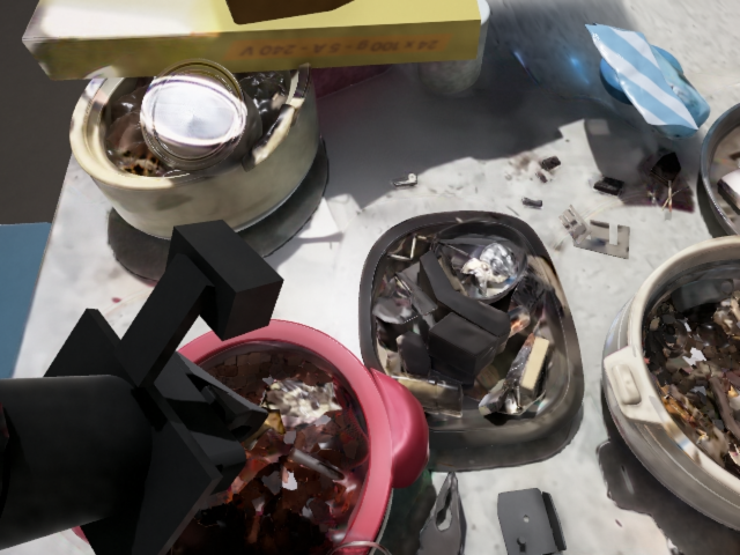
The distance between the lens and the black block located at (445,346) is 382 mm.
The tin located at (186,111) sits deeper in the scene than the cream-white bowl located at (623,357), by 80 mm.
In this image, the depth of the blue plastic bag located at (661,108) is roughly 422 mm.
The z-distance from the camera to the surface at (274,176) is 468 mm.
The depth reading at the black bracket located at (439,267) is 412 mm.
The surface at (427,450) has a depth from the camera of 325 mm.
